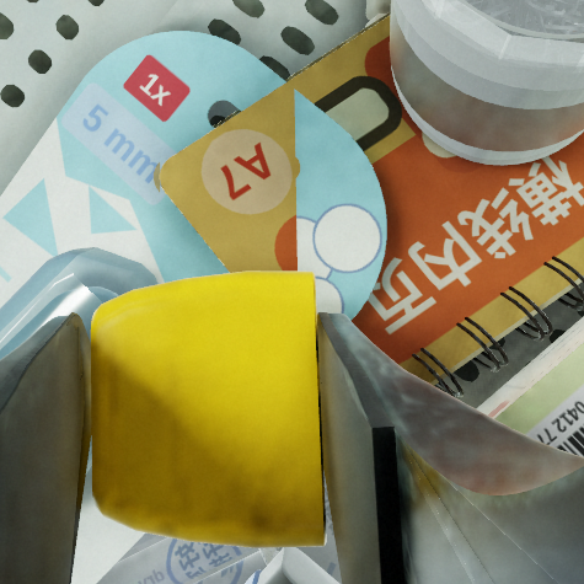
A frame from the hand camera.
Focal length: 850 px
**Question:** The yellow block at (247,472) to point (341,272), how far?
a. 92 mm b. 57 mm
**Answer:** b

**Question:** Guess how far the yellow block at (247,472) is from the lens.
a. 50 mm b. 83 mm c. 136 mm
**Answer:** c

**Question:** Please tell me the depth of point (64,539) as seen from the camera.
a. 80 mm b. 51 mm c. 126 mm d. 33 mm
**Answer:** c

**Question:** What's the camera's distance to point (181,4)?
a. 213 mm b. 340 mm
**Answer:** a

